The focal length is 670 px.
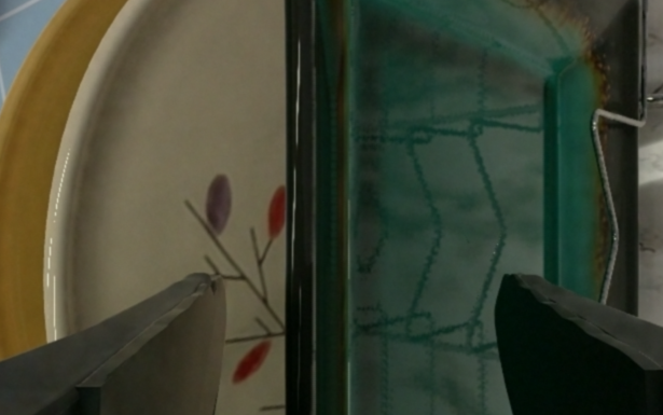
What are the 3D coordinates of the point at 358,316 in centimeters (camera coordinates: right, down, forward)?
(0.5, 2.2, 13.4)

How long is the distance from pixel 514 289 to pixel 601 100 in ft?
0.544

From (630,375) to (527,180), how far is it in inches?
6.06

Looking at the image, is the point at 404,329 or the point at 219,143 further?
the point at 219,143

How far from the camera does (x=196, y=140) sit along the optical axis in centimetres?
16.5

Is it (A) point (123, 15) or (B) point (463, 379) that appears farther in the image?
(B) point (463, 379)

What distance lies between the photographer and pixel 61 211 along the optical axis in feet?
0.448

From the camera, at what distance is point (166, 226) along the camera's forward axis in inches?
6.32

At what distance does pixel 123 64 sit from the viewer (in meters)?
0.149

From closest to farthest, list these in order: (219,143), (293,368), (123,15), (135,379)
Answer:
1. (135,379)
2. (293,368)
3. (123,15)
4. (219,143)

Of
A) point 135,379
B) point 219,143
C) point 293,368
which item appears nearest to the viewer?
point 135,379

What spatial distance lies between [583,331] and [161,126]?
0.114 metres

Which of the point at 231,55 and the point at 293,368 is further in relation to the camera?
the point at 231,55

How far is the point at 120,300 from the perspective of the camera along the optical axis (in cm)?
15.3

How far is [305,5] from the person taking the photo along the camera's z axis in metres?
0.089

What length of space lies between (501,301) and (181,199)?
0.085m

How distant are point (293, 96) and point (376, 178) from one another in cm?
5.3

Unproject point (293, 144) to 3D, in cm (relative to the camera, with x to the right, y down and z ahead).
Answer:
(-0.5, -0.8, 8.9)

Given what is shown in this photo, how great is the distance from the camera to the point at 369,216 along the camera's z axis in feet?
0.449

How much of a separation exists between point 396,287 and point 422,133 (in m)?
0.036

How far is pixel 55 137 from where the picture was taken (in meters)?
0.163

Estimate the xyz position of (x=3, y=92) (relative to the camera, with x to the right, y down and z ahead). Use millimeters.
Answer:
(-212, -75, 435)

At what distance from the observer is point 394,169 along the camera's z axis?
14.5 cm
